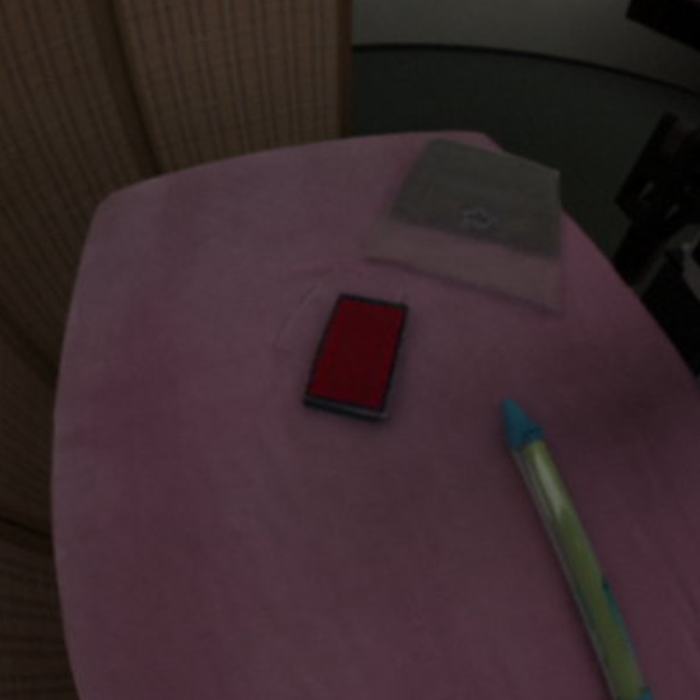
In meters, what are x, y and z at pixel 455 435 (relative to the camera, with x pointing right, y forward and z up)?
(0.093, 0.355, -0.075)

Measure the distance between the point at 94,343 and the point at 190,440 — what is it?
7.35 inches

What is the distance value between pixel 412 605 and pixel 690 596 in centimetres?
26.8

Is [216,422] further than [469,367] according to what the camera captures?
No

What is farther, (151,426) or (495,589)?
(151,426)

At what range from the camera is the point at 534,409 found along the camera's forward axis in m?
0.37

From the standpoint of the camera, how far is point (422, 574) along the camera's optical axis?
0.942ft

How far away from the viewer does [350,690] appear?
235 millimetres

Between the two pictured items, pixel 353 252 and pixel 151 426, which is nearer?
pixel 151 426

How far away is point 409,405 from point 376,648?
0.21 m

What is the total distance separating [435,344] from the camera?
412mm

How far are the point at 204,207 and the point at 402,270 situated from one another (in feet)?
1.00

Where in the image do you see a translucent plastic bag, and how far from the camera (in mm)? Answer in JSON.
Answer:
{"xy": [436, 228], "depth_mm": 513}

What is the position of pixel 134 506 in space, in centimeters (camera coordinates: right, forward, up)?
(-19.3, 31.9, -13.4)

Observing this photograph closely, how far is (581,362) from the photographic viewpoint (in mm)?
398

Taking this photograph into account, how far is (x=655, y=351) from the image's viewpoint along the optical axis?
0.40 m

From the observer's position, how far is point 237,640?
0.26m

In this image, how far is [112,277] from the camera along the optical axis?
1.587 ft
